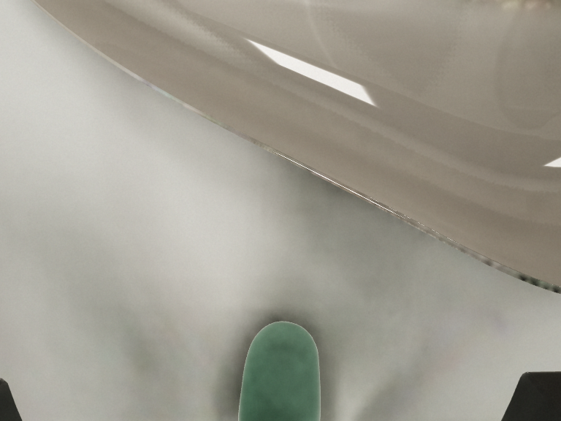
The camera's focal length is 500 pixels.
**I need to know which is nearer the camera, the point at column 322, row 58 or the point at column 61, row 251.
Options: the point at column 322, row 58 | the point at column 61, row 251**
the point at column 322, row 58

**Of the two, the point at column 147, row 130 and the point at column 96, row 351, which is closest to the camera?
Options: the point at column 96, row 351 | the point at column 147, row 130**
the point at column 147, row 130

**Estimate depth: the point at column 359, row 137.
Options: 18 inches | 9 inches | 4 inches | 36 inches**
4 inches

**Tell me the distance between the camera and the point at column 196, row 227.
Options: 11 inches | 5 inches**
5 inches

**Work out how far the point at column 310, row 285 is from the camera's viewpoint.
Options: 11 inches | 5 inches**
5 inches

**Find the distance between the point at column 359, row 137 and the point at column 147, row 130.**
2 inches

